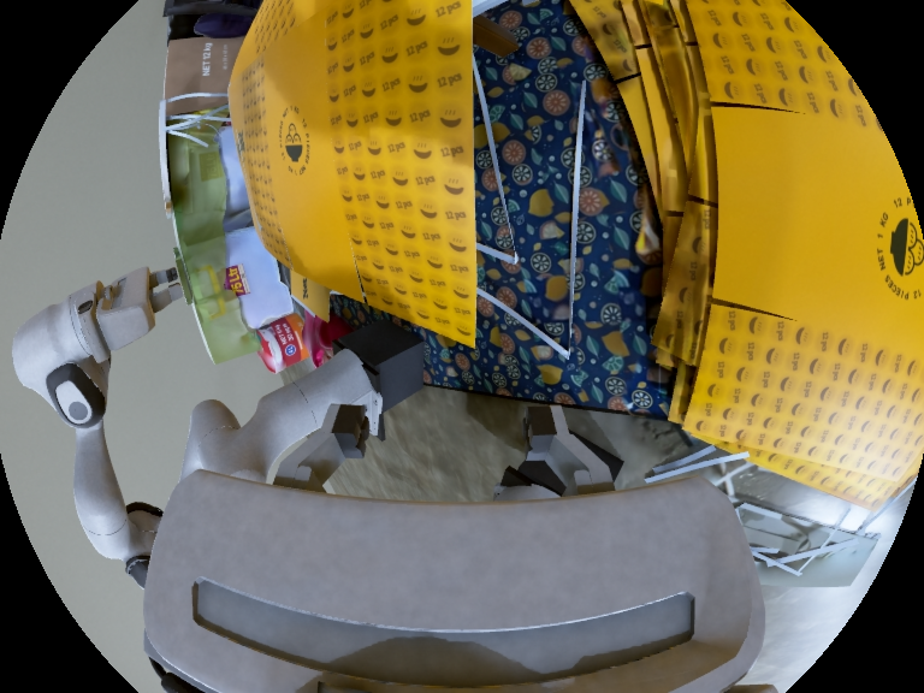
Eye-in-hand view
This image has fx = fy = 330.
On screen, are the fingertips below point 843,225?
yes
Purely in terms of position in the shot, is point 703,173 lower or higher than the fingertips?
higher
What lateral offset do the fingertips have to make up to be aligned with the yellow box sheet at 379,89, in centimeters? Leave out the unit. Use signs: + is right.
-6.3
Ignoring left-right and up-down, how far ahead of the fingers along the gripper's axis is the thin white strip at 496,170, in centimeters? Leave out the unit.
41.3
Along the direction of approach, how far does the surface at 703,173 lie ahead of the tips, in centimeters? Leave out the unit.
19.5
